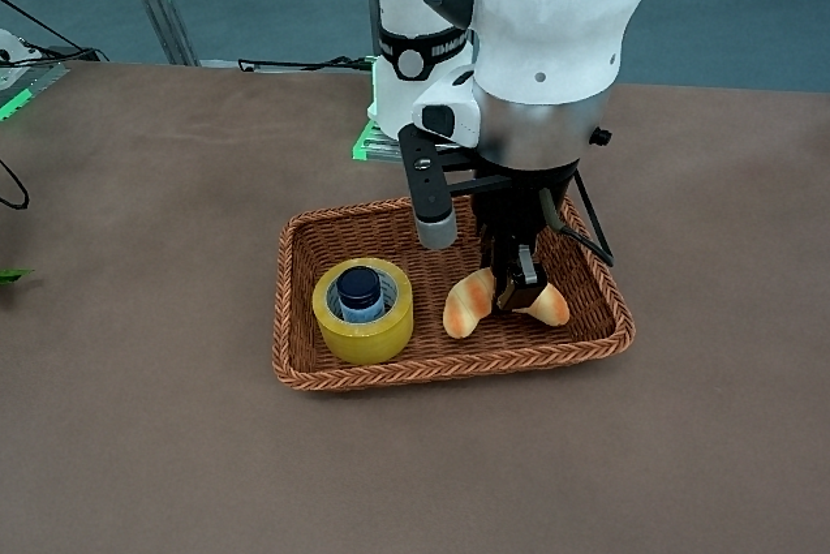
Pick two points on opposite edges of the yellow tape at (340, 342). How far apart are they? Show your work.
Real span ≈ 12.0 cm
Edge pixels: (362, 258), (362, 364)
Span in the image = 364 - 258 = 106 px
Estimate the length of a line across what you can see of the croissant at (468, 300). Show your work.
Real span ≈ 4.5 cm
Edge pixels: (453, 286), (485, 316)
Span in the image = √((485 - 453)² + (316 - 286)²) = 44 px
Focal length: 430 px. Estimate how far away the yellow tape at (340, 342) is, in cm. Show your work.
Depth = focal length × real span / span in the image = 430 × 12.0 / 106 = 48.7 cm
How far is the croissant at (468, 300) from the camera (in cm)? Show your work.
Depth = focal length × real span / span in the image = 430 × 4.5 / 44 = 44.0 cm
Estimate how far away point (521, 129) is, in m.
0.276
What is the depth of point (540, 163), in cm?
29.1
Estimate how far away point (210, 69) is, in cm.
96.7
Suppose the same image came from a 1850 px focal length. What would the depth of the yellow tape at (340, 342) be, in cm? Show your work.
Depth = focal length × real span / span in the image = 1850 × 12.0 / 106 = 209.4 cm
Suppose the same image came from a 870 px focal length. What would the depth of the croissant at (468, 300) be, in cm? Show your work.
Depth = focal length × real span / span in the image = 870 × 4.5 / 44 = 89.0 cm
